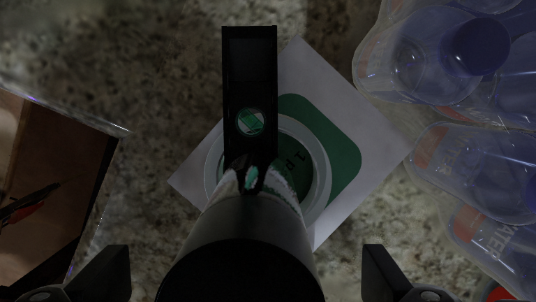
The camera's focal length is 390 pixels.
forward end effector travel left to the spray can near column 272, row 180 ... 4cm
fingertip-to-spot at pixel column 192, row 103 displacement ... 7cm to the left / 5cm up / 24cm forward
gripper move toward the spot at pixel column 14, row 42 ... 24cm to the left / 11cm up / 24cm forward
